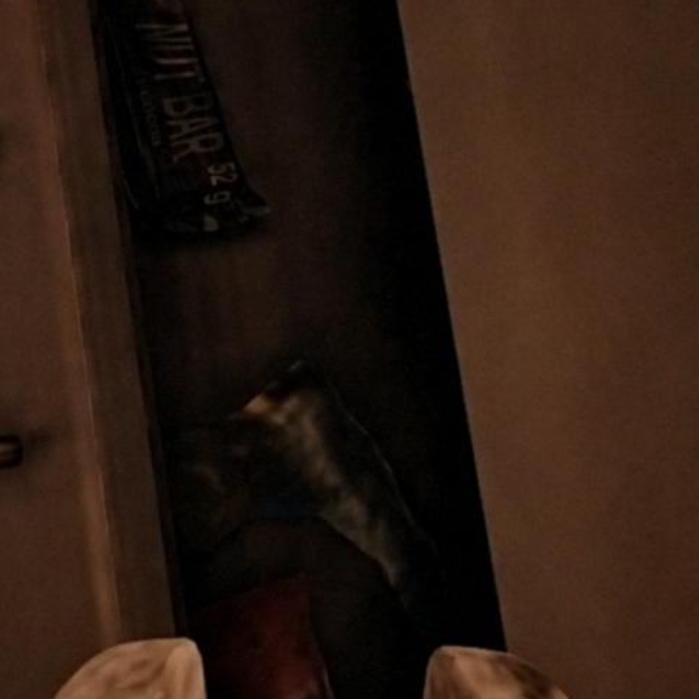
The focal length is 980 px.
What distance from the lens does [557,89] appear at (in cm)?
17.6

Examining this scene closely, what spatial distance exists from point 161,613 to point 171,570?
0.024 meters

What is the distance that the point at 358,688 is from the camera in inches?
18.22

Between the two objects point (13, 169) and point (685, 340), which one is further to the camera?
point (13, 169)

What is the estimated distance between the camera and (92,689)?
0.098 metres

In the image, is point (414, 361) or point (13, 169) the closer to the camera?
point (13, 169)

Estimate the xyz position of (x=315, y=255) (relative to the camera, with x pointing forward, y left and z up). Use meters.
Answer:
(0.490, 0.017, 0.047)

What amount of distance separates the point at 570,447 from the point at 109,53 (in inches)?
11.33

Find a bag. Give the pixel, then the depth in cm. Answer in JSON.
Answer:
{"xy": [291, 447], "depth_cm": 41.2}

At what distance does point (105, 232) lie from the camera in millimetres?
276

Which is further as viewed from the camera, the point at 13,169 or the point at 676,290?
the point at 13,169

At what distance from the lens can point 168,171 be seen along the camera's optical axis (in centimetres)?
40.4

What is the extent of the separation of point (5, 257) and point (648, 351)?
196 millimetres

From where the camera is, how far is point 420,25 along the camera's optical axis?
0.193 m

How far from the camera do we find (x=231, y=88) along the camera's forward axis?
0.463 metres

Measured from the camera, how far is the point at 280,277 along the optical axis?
467 mm

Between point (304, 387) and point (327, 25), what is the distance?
0.705 feet

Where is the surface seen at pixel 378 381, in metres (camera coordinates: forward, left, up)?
(0.512, -0.015, -0.017)
